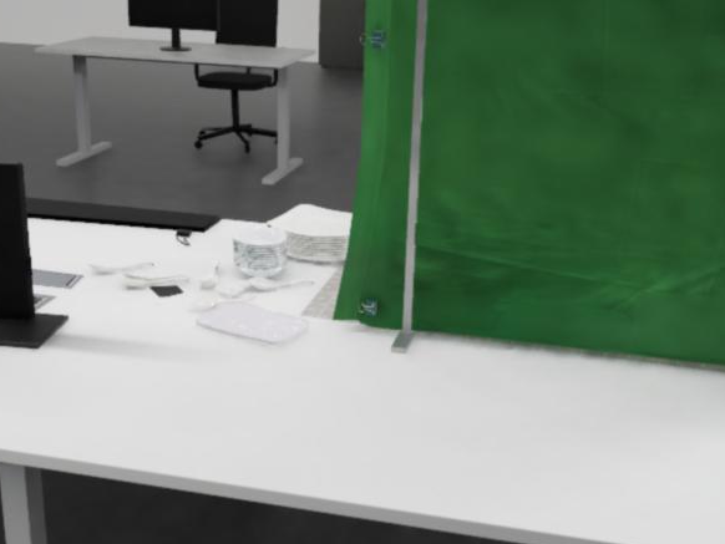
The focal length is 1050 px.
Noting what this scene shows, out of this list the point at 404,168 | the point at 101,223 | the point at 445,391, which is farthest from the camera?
the point at 101,223

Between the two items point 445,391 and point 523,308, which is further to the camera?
point 523,308

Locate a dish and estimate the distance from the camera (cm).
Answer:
(247, 237), 255.8 cm

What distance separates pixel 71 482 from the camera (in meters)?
3.03

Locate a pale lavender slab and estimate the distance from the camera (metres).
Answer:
(237, 319), 2.213 metres

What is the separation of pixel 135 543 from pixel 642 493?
158.2cm

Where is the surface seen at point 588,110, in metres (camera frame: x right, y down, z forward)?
(0.426, -0.305, 1.984)

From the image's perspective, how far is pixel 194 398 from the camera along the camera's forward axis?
187.2 centimetres

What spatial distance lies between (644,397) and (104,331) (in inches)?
42.70

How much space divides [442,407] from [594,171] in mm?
550

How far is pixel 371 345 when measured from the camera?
213.5 cm

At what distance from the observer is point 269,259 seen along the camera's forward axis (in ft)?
8.14

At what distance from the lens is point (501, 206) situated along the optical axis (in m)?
2.08

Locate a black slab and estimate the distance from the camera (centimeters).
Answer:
[165, 218], 292.9 centimeters

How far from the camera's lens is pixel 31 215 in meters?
2.94

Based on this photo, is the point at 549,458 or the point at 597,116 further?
the point at 597,116

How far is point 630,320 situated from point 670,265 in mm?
135

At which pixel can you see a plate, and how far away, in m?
[338, 223], 2.753 m

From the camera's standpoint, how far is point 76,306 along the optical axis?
229.2 centimetres

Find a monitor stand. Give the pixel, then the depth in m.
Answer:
(14, 267), 2.140 m

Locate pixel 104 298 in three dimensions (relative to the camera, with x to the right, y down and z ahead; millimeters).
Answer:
(-579, 59, 2350)

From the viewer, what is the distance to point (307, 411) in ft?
6.03
